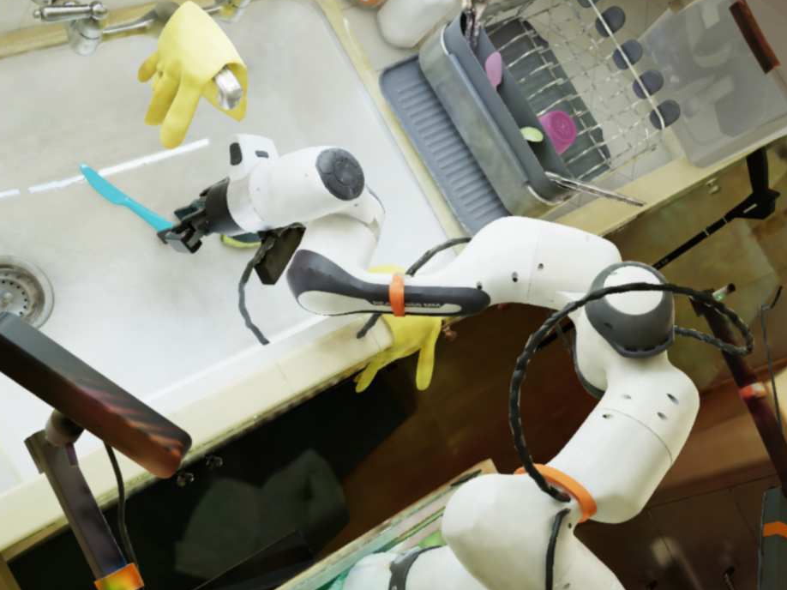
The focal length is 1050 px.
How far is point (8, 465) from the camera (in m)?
1.143
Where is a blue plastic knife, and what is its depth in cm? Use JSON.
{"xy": [90, 173], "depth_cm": 148.6}
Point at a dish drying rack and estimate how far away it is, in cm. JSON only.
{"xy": [609, 16], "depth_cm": 174.9}
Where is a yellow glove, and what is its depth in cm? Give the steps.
Location: (200, 49)
Edge pixels: (150, 86), (237, 52)
Size in the image = sqrt((237 - 150)**2 + (86 - 52)**2) = 93 px
Real size ~ 11.4 cm
Depth = focal length * real size / size in the image = 1050 * 11.4 / 93 = 128.7 cm
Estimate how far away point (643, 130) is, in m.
1.913
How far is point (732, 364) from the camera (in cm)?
149.5
